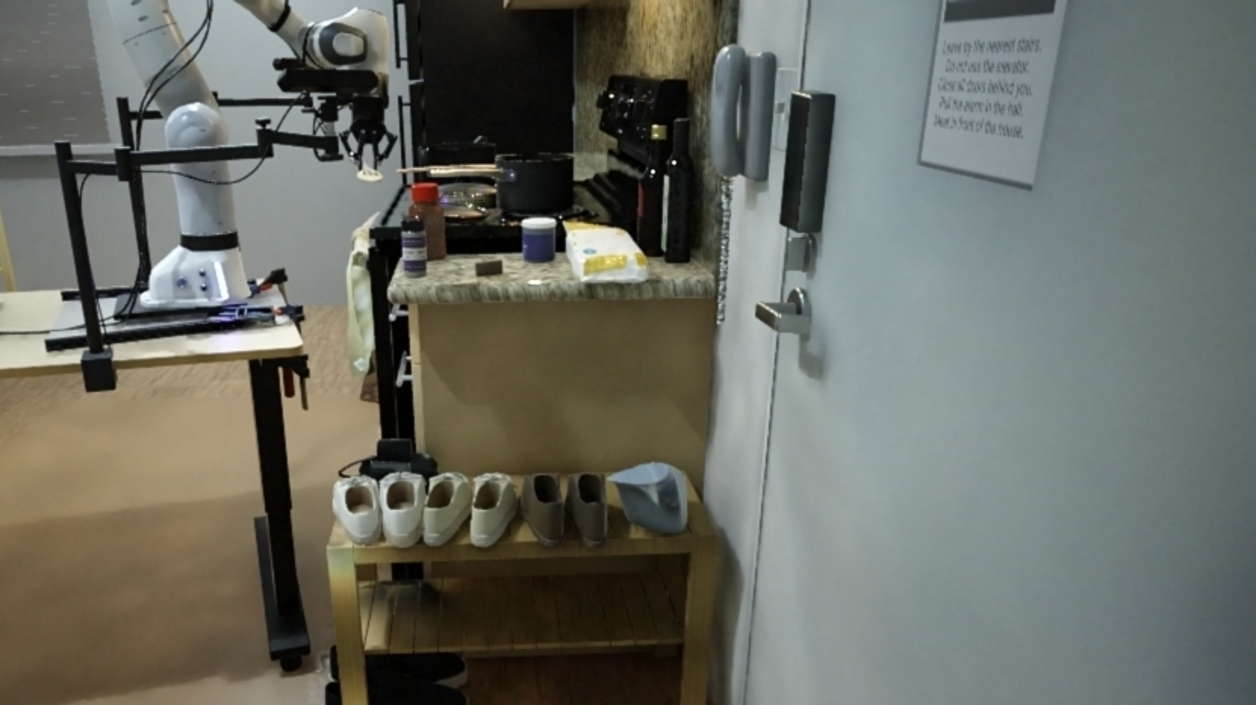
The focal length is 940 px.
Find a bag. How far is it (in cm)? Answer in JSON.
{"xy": [648, 496], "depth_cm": 163.2}
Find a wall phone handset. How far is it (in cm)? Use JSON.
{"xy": [736, 155], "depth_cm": 148.9}
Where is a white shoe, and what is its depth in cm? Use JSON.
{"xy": [356, 519], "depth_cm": 162.6}
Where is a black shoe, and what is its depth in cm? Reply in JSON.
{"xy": [389, 702], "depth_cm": 182.1}
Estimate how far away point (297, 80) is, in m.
1.467
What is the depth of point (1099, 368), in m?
0.672
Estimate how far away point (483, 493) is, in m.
1.710
